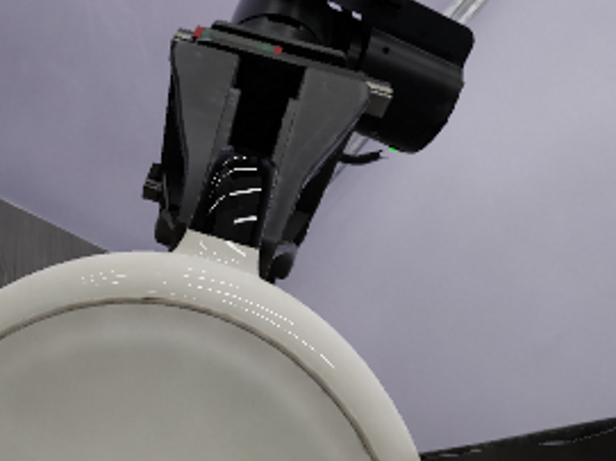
### I need the actual distance from the point at [37, 434] to the point at [37, 94], not the on-screen one. Round it. Write numbers in words.
sixty-eight centimetres

### How far would I have to move to get from the point at [469, 441] to the point at [308, 69] in a straight line? Round it. Write numbers in words.
fifty-four centimetres

### Depth estimate for the point at [483, 44], please. Round it. Write numbers in words.
eighty-two centimetres

### Does the gap between the lens and the point at [469, 441] exceed 100 centimetres?
no

### quick q: the point at [37, 434] under 3.3 centimetres from the cam?
no

### How do the point at [485, 169] and the point at [308, 69] compare, which is closer to the camera?
the point at [308, 69]

